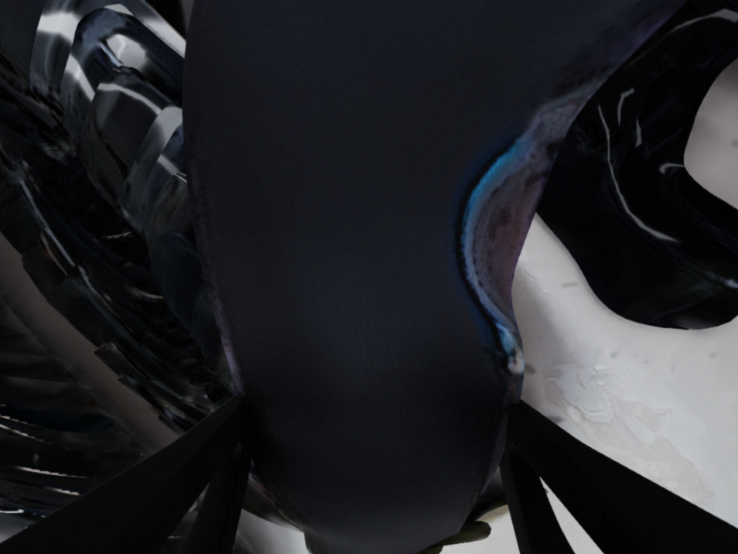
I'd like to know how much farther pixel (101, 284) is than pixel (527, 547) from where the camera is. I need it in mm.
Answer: 128mm
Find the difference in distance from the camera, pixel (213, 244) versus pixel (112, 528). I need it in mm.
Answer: 36mm
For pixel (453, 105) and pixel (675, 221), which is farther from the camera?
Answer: pixel (675, 221)
